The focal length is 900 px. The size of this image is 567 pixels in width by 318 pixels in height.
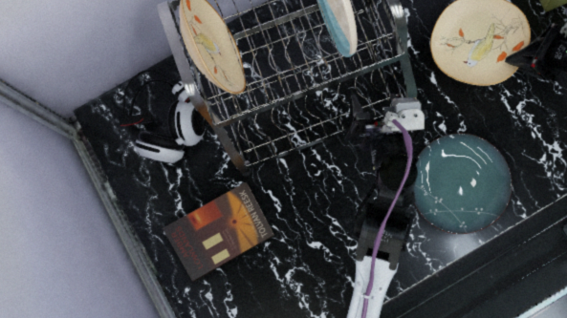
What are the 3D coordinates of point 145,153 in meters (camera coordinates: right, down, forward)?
(-0.283, -0.013, 1.888)

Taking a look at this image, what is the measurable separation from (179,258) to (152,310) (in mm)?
143

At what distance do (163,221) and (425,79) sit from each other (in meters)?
0.64

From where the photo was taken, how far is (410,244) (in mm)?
1873

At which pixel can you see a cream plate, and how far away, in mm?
[484,46], 1813 mm

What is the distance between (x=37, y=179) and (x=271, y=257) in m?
0.50

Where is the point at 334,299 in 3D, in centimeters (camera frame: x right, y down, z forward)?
(10.6, 29.1, 187.4)

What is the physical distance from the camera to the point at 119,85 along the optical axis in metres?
2.02

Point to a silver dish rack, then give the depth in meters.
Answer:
(167, 9), 1.590 meters

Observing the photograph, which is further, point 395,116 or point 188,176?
point 188,176

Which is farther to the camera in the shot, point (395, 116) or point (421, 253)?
point (421, 253)

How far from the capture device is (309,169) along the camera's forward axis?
1.93 metres

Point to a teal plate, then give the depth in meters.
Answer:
[446,184], 1.875 meters

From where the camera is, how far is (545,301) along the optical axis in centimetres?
181.4

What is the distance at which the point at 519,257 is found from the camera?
1.84 metres

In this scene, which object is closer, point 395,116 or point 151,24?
point 395,116

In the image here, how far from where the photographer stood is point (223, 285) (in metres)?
1.91

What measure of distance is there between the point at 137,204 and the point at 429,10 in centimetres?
76.3

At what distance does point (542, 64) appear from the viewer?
169.8 centimetres

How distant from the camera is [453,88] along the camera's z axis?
1919mm
